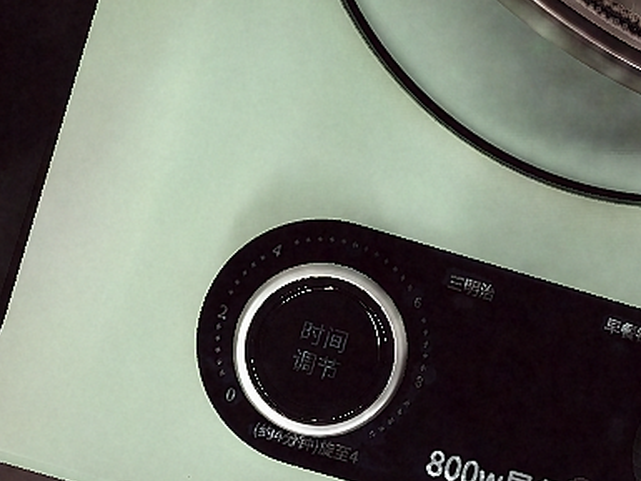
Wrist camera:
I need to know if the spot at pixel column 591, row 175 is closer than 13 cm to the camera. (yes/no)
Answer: No
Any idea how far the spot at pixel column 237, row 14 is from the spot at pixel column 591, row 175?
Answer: Roughly 7.9 cm
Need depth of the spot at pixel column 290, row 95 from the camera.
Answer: Roughly 20.1 cm
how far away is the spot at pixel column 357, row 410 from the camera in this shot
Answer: Roughly 17.7 cm
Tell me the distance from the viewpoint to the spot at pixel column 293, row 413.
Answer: Roughly 17.7 cm
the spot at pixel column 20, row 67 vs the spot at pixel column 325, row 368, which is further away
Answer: The spot at pixel column 20, row 67
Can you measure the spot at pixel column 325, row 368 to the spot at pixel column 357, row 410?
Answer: Roughly 1.0 cm
